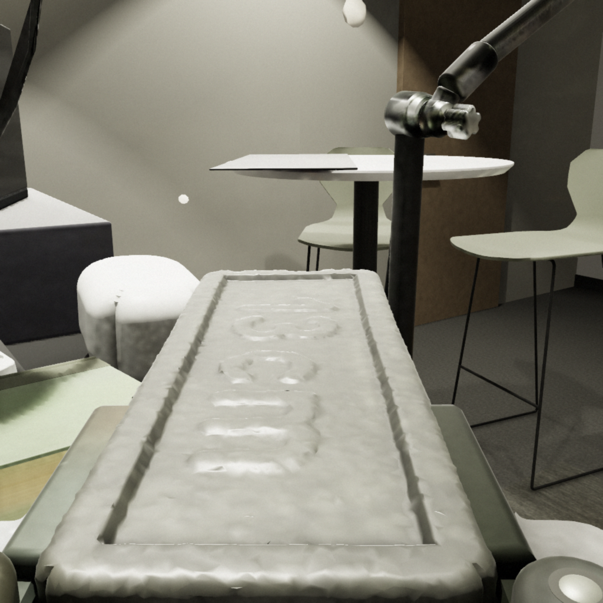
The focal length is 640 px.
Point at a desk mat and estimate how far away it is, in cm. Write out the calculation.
Position in the image: (276, 162)
Edges: (226, 162), (353, 161)
Size in pixels = √((353 − 226)² + (162 − 161)²) = 127 px
Physical size ≈ 32.8 cm
Depth = focal length × physical size ÷ size in pixels = 640 × 32.8 ÷ 127 = 165.3 cm
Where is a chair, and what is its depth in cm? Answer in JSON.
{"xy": [529, 255], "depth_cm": 190.7}
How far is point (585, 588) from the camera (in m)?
0.061
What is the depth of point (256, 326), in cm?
14.1
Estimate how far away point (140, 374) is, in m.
0.526
